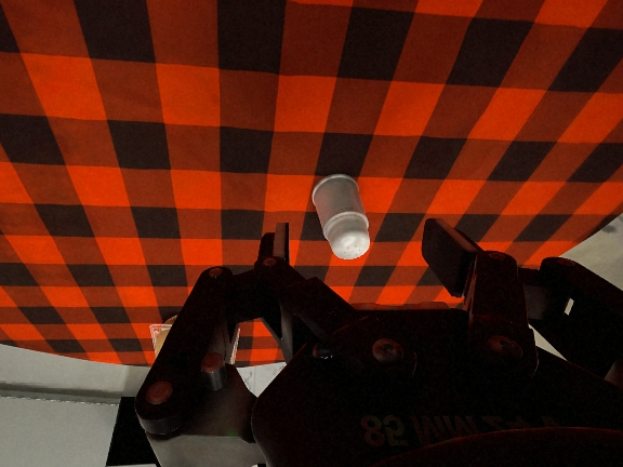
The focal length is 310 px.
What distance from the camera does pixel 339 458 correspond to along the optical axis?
0.189 ft

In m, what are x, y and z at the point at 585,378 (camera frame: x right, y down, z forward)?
(0.061, 0.032, 0.076)

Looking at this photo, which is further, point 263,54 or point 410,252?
point 410,252

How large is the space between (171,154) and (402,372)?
0.779 feet

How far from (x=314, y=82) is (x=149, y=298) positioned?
1.008 ft

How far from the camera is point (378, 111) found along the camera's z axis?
0.798 ft

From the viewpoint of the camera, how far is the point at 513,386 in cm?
6.8

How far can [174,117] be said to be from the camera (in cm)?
22.2

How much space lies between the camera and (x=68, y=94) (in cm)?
20.1

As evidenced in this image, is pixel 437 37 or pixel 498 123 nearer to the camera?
pixel 437 37

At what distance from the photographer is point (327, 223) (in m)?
0.250

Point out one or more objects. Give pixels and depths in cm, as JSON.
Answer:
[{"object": "light grey shaker", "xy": [341, 194], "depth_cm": 25.9}]

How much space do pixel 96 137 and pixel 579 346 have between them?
0.292m

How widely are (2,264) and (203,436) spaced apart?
37.5 centimetres

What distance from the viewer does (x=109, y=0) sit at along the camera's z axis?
17.1 centimetres

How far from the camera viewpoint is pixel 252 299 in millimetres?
112

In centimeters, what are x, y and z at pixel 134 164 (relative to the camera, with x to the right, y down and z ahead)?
(-14.4, -5.6, 24.3)

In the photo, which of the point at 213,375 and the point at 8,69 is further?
the point at 8,69
